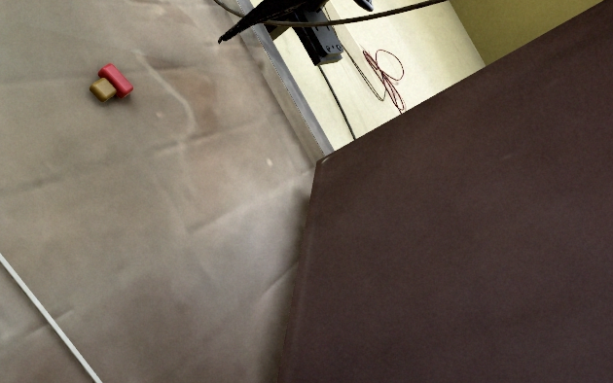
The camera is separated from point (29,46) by thirty-three centimetres.
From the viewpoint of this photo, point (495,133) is thirty-six centimetres away.
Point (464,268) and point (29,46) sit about thirty-four centimetres from each other.
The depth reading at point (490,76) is forty-one centimetres.
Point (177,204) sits thirty-eight centimetres from the camera.
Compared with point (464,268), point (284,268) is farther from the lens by fifteen centimetres.
